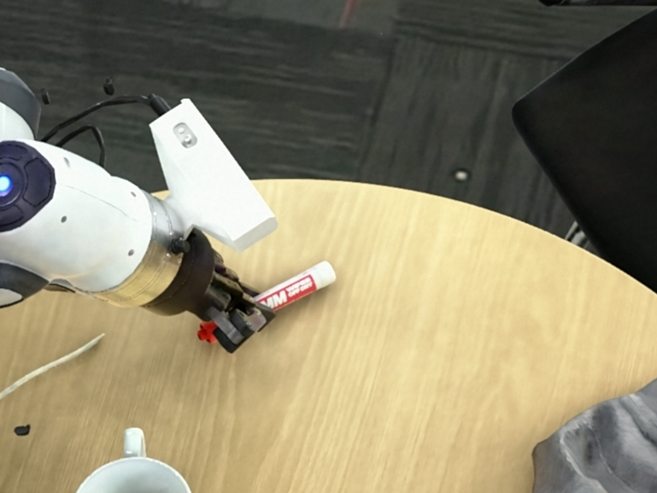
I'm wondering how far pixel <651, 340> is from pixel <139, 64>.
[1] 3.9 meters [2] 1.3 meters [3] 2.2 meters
[2] 1.3 meters
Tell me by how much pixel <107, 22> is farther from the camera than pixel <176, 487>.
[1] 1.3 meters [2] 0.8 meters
[1] 1.3 meters
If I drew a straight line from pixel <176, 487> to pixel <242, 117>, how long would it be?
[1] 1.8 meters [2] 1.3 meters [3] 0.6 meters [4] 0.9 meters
[2] 1.3 meters
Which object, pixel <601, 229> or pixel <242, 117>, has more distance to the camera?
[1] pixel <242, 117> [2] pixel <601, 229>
[1] pixel <242, 117>
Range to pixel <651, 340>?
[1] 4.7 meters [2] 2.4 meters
[2] 2.4 meters
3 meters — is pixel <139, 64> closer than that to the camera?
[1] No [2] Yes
[1] No
